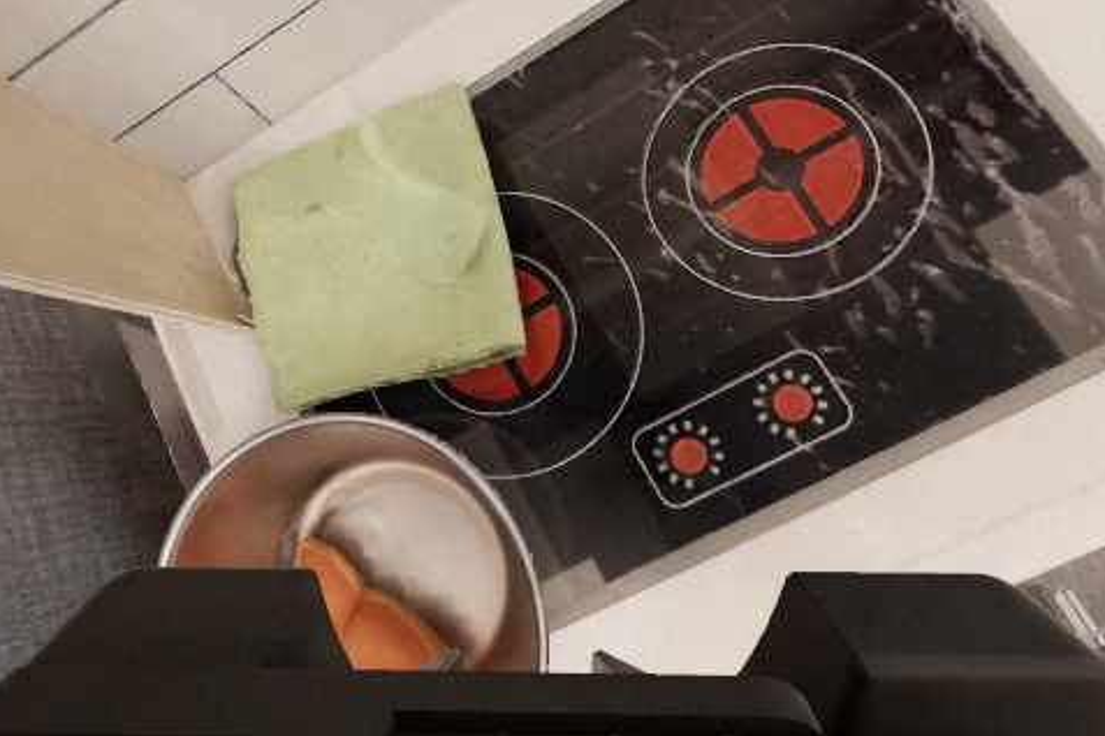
- the green cloth located at x=422, y=295 breadth (inches): 4
- the green cloth located at x=422, y=295 depth (inches): 8
